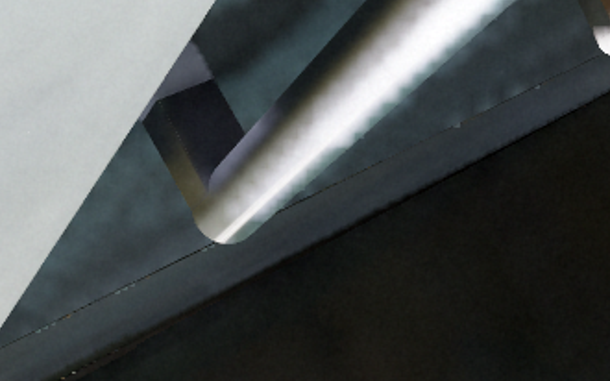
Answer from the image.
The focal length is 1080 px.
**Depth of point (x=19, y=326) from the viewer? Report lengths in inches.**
16.8 in

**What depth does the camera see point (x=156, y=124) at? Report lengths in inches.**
9.4 in

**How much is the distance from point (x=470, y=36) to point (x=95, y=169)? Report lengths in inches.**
2.4 in

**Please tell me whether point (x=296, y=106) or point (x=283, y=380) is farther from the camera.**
Point (x=283, y=380)

